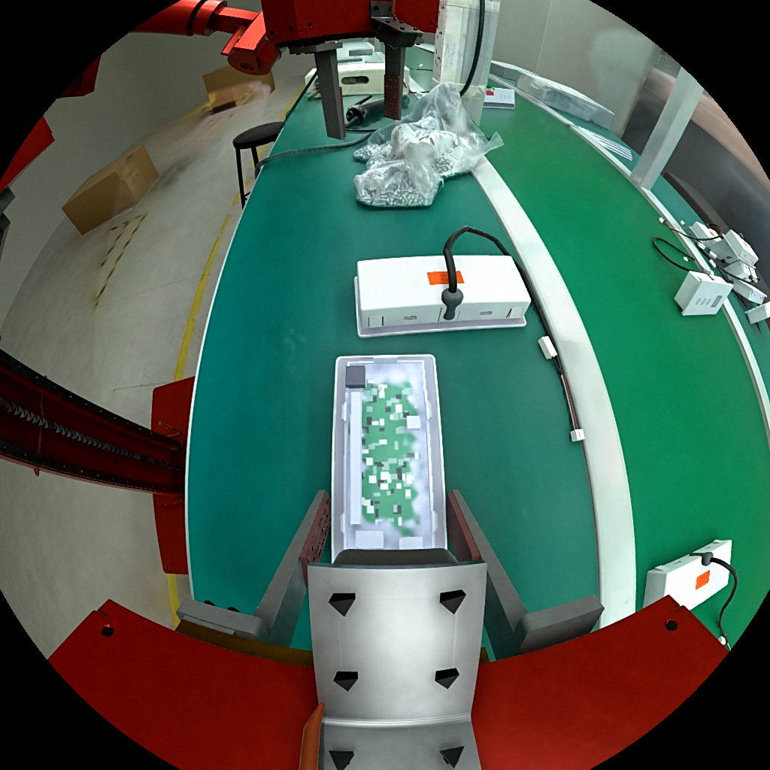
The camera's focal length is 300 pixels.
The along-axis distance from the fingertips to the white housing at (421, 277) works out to 80 millimeters.
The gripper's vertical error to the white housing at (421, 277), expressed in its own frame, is 136 millimeters up.
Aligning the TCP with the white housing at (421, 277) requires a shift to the right.
